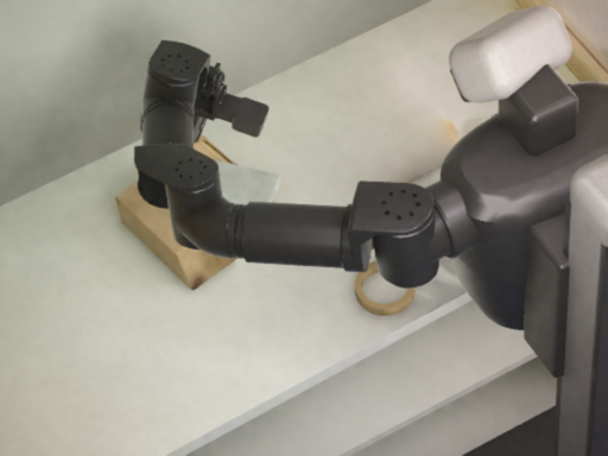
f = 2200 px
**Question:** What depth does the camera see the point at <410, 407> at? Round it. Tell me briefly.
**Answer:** Depth: 12 ft.

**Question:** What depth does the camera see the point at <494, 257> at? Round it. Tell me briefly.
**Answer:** Depth: 10 ft.

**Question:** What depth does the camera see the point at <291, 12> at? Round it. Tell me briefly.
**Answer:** Depth: 12 ft.

